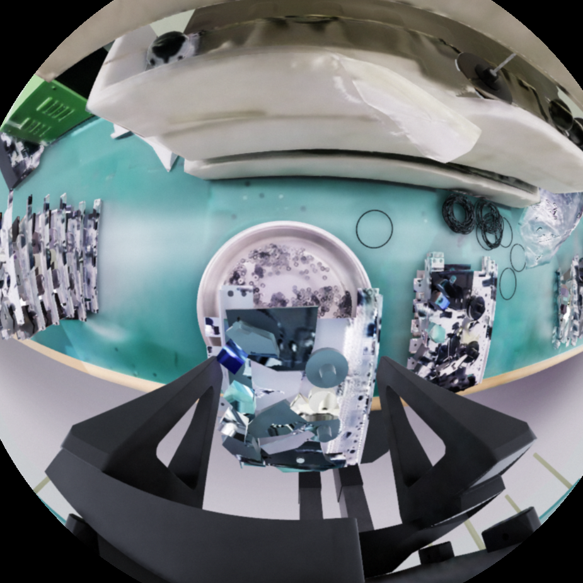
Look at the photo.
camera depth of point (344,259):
166 mm.
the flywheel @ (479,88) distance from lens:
54 mm.
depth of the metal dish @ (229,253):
167 mm.
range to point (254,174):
169 mm.
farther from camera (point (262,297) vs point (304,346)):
Point (262,297).
